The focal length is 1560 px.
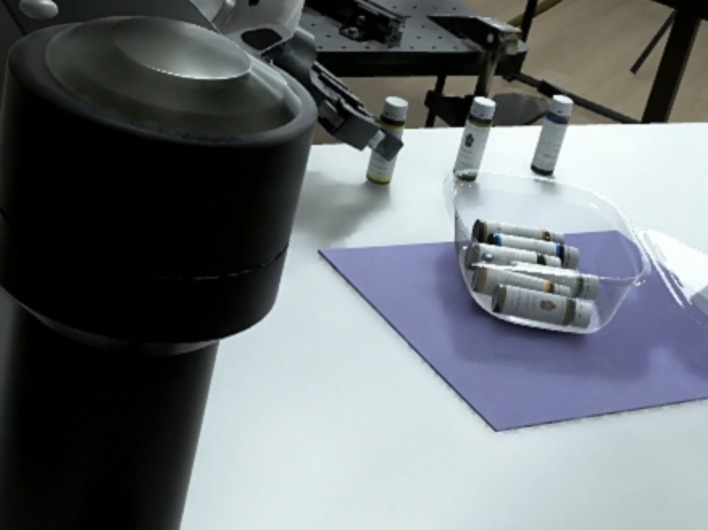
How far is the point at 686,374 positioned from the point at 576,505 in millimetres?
237

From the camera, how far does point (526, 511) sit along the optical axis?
3.300 ft

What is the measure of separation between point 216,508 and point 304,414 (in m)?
0.131

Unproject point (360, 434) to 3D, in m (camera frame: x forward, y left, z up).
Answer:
(1.046, -0.004, -0.113)

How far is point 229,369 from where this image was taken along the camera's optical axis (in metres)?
1.083

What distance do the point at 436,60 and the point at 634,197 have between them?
0.293m

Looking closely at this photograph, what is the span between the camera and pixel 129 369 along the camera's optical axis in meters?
0.737

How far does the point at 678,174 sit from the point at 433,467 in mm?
700

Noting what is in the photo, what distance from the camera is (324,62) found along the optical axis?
1618mm

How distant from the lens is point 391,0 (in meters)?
1.823

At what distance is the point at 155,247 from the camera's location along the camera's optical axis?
67.6cm

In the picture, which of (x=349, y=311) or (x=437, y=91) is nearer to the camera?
(x=349, y=311)

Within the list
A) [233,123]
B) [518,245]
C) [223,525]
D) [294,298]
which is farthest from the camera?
[518,245]

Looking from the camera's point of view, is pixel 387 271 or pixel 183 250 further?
pixel 387 271

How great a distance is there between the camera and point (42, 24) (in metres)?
0.746

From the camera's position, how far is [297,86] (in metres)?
0.742

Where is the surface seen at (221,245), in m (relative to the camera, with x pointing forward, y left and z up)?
(0.687, 0.057, 0.008)
